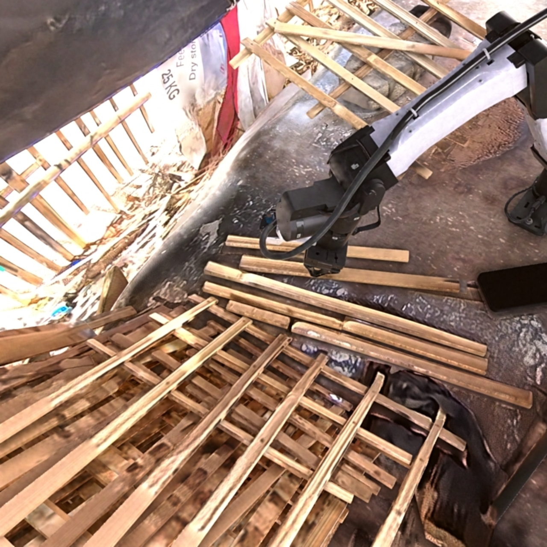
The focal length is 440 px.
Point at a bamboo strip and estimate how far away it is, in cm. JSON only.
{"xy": [481, 364], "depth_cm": 72.6}
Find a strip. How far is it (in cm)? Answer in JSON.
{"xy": [389, 277], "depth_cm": 82.2}
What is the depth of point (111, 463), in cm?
52.7
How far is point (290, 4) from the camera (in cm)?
104.5
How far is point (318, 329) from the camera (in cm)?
79.0
